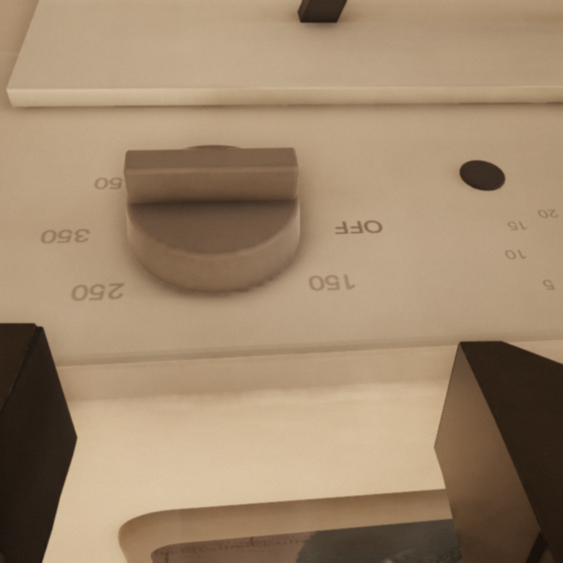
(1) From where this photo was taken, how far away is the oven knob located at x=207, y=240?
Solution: 11.8 cm
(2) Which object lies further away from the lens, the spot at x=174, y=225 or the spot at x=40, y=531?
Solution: The spot at x=174, y=225
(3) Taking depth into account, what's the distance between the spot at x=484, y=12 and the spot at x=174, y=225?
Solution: 14.8 cm
